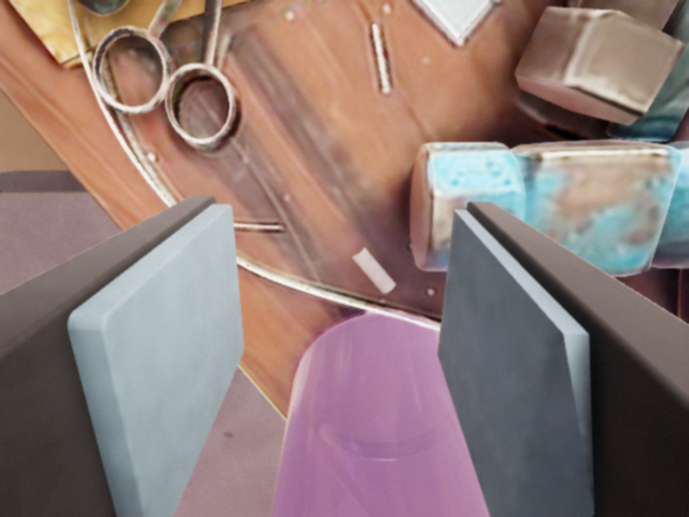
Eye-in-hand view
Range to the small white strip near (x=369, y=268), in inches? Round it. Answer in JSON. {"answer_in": 6}
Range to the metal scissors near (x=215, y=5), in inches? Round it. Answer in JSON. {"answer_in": 5}
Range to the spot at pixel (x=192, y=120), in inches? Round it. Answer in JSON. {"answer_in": 6}
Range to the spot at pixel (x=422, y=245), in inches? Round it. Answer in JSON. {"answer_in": 5}
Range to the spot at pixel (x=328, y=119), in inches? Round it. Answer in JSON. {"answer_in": 6}
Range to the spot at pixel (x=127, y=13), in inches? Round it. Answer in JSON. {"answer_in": 5}
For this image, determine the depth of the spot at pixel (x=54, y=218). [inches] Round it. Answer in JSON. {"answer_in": 20}
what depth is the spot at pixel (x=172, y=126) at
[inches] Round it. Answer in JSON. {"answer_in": 6}
